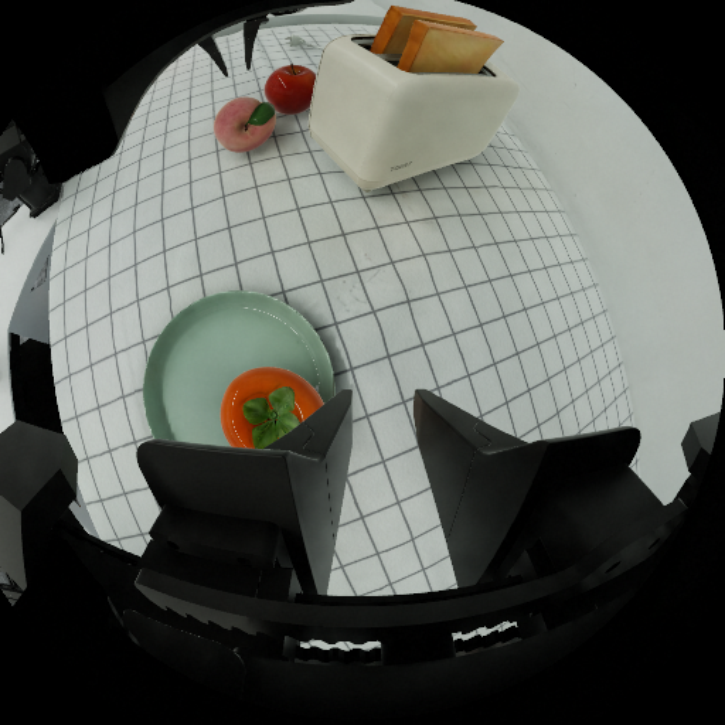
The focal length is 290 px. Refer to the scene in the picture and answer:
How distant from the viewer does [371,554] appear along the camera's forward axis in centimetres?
25.5

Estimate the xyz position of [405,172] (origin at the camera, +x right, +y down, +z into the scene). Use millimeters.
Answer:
(48, -210, 276)

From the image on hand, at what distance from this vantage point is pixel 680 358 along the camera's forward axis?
26.6 centimetres

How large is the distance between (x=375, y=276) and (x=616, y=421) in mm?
448

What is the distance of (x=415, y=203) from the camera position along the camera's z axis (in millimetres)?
321

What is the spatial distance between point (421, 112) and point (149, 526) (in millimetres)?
476

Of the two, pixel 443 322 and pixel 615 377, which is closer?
pixel 443 322

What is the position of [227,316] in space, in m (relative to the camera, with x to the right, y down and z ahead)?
(-0.130, -0.044, 0.260)

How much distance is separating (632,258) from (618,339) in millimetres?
149

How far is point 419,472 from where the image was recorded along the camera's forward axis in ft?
0.91

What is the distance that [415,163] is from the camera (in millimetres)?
268

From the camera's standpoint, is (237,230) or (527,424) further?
(527,424)

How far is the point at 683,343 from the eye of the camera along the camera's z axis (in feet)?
0.84

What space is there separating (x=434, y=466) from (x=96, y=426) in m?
0.34

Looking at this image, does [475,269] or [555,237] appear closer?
[475,269]

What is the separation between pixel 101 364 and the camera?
228mm

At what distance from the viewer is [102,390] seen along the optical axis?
0.739ft
